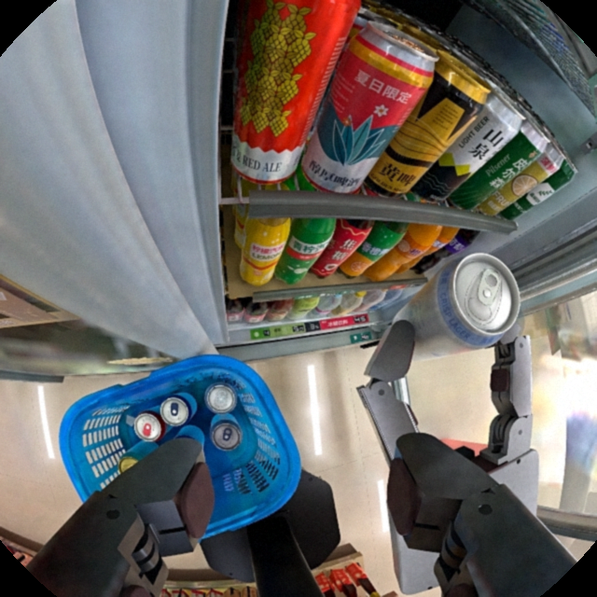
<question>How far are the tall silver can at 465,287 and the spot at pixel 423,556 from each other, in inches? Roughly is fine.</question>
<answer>approximately 9 inches</answer>
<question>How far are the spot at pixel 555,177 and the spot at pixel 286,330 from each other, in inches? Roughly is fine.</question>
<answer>approximately 28 inches</answer>
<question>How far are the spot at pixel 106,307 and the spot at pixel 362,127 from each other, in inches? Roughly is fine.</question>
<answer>approximately 8 inches</answer>
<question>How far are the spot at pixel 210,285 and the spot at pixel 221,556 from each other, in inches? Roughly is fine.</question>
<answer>approximately 40 inches</answer>
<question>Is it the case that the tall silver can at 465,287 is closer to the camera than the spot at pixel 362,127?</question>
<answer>yes</answer>
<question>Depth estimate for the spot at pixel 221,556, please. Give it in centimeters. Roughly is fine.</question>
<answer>approximately 60 centimeters</answer>
